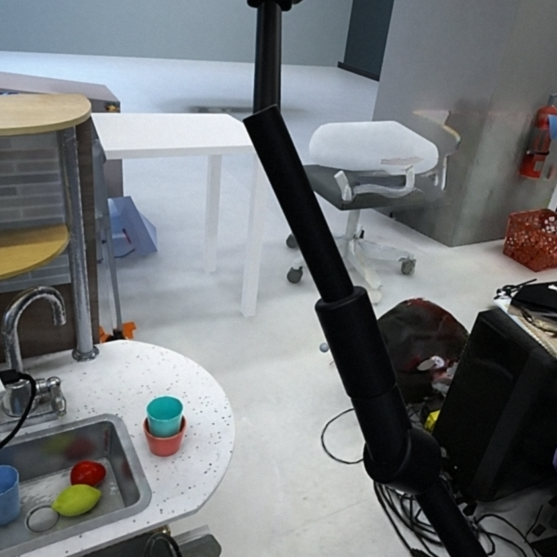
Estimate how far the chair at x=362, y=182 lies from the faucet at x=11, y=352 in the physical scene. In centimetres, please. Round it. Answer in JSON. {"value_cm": 172}
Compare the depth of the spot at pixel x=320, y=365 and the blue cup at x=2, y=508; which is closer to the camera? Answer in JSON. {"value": "blue cup at x=2, y=508"}
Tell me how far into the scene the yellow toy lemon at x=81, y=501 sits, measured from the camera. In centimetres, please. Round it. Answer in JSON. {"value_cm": 72}
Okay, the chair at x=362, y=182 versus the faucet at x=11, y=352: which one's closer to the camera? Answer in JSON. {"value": "faucet"}
